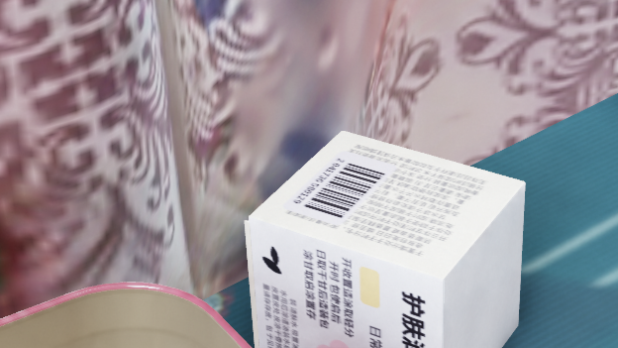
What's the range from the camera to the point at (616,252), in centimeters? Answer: ~38.4 cm.
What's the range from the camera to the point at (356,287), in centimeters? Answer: ~32.2 cm.
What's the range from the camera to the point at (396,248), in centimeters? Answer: ~31.7 cm.
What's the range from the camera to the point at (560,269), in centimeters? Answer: ~37.9 cm.
